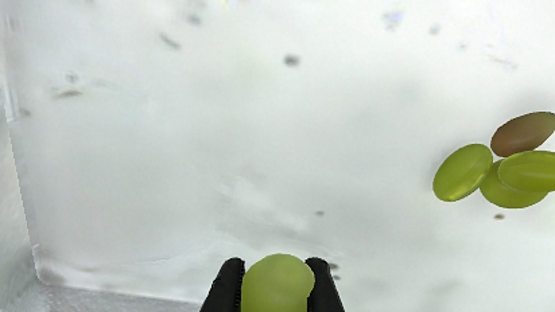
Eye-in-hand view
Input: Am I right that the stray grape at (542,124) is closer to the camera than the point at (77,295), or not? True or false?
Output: true
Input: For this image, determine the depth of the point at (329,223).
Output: ~0.208m
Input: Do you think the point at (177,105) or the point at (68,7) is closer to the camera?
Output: the point at (68,7)
